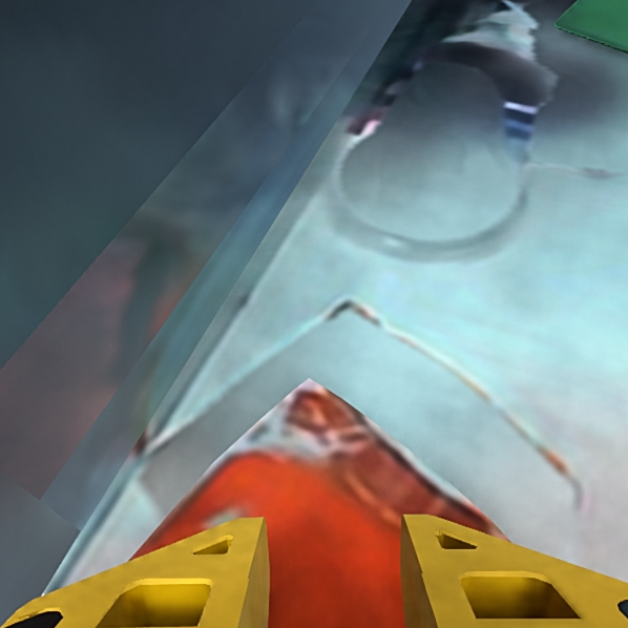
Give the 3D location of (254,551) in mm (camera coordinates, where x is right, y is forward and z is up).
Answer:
(-8, 74, -32)

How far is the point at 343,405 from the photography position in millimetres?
134

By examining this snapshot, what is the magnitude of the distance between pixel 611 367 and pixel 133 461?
4.78 inches

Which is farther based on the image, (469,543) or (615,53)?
(615,53)

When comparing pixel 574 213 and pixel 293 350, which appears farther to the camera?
pixel 574 213

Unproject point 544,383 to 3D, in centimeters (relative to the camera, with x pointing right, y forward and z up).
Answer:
(5.8, 13.8, -1.8)

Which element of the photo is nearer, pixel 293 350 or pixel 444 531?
pixel 444 531

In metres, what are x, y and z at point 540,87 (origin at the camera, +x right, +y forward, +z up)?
(0.088, 0.213, 0.088)

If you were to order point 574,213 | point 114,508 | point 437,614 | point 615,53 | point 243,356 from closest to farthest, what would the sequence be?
point 437,614
point 114,508
point 243,356
point 574,213
point 615,53

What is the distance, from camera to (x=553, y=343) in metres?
0.145

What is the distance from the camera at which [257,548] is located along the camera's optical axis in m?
0.077

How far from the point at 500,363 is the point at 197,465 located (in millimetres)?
80

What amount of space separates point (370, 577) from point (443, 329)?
66mm

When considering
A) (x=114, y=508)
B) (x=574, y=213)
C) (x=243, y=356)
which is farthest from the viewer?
(x=574, y=213)

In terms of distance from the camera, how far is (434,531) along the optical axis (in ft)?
0.259

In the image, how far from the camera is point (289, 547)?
0.380 feet

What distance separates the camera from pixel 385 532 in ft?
0.383

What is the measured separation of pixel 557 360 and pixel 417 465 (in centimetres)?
4.8

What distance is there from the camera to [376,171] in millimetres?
188

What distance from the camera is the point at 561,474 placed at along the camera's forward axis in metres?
0.125

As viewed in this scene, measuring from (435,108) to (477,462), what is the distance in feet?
0.455

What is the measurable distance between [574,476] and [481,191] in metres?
0.095

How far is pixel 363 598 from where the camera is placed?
11.0cm
